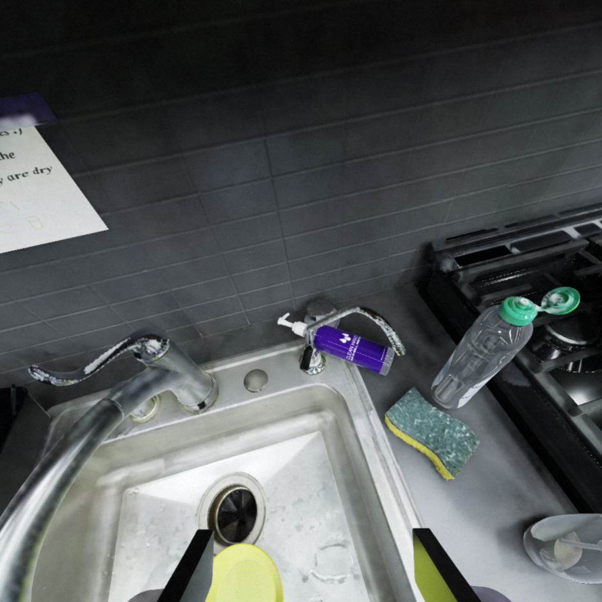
true distance point (238, 60) to point (465, 546) (inches)	23
true distance the clear soap pump bottle @ (572, 539) to the clear dish soap bottle @ (496, 329) (inches)	8
true distance the stove grate @ (577, 419) to the purple bottle @ (326, 337) (inches)	13
true distance point (438, 532) to point (263, 286) (inches)	17
true distance point (359, 241) to point (401, 95) (inches)	8
the clear dish soap bottle @ (496, 329) depth (inches)	11
depth to the purple bottle @ (326, 337) (inches)	18
